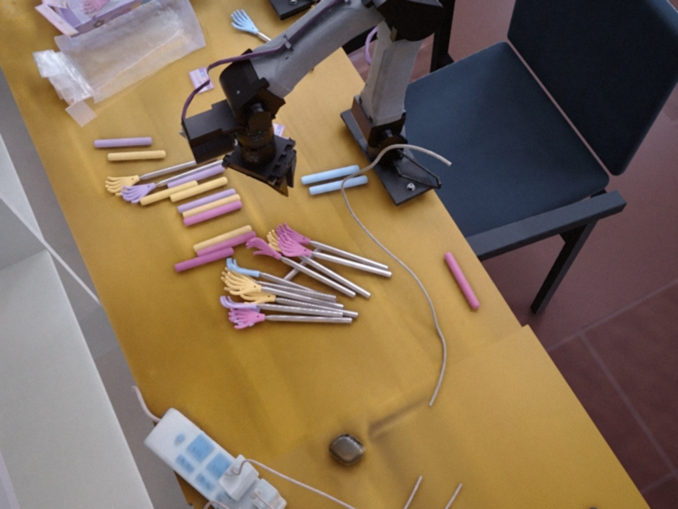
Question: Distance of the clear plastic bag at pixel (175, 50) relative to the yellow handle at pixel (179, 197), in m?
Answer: 0.32m

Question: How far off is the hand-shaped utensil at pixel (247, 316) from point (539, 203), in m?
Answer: 0.74m

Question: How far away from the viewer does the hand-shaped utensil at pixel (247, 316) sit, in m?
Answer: 1.28m

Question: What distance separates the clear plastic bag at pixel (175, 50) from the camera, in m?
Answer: 1.51m

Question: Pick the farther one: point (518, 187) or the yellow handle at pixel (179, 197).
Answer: Point (518, 187)

